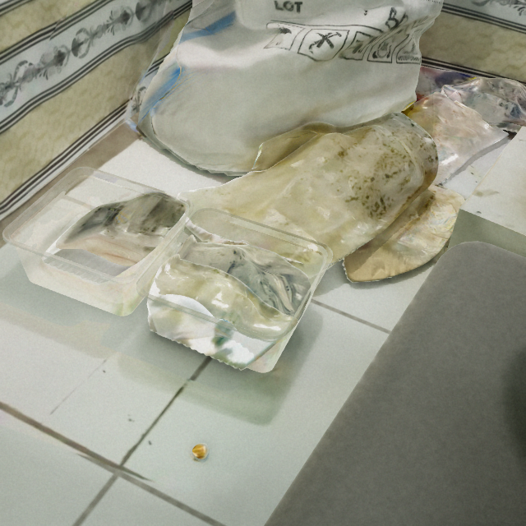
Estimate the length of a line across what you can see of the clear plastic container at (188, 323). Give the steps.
Physical span ≈ 17.3 cm
Opposite edges: (157, 257), (303, 312)
Span in the image = √((303 - 157)² + (312 - 257)²) = 156 px
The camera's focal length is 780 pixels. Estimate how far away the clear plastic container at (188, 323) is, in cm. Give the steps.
Depth = focal length × physical span / span in the image = 780 × 17.3 / 156 = 86.5 cm
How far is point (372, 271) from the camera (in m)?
0.949
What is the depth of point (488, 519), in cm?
49.0
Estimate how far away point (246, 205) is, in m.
0.998
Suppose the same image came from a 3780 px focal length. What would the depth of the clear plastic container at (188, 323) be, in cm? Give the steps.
Depth = focal length × physical span / span in the image = 3780 × 17.3 / 156 = 419.2 cm
